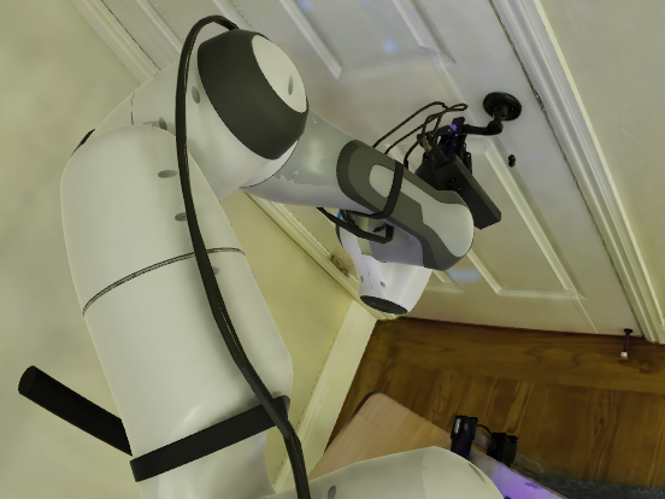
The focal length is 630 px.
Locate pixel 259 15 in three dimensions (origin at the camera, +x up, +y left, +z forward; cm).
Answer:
(39.8, 13.6, 102.8)

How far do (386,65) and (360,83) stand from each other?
7.3cm

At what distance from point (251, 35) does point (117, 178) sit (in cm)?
15.4

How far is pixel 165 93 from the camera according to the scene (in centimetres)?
42.7

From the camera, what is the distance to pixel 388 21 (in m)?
0.91

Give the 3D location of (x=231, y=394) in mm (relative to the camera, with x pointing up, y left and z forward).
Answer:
(-77, 54, 325)

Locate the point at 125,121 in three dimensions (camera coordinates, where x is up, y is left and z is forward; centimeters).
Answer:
(8.9, 15.5, 44.0)

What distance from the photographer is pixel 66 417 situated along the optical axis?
0.53m

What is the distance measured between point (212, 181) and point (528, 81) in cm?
62.8

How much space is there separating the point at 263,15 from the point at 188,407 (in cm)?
85.5

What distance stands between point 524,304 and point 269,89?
1.31 meters

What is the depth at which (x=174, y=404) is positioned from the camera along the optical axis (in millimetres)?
319

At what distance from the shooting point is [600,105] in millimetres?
873

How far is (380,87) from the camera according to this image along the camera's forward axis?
3.481ft

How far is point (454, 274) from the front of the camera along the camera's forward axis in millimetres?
1583

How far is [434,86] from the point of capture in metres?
1.00

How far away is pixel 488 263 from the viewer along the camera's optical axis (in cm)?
146.6

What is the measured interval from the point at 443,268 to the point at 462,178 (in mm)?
150
